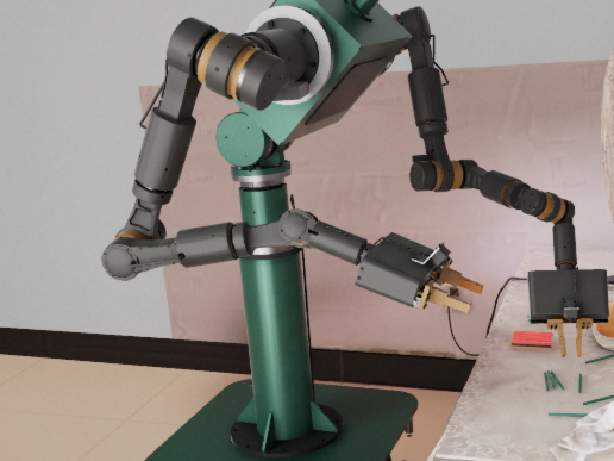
* **farther from viewpoint the point at 188,112 vs the point at 558,248:** point at 558,248
* **camera proximity the point at 413,99 vs the point at 555,298:** point at 555,298
* **depth reading for the point at 434,99 (m):** 1.95
* **the point at 282,1 camera depth (m):** 1.54
* **measured distance the point at 612,56 to the point at 555,298 (m):** 0.47
* **depth reading for the point at 612,56 (m):** 1.66
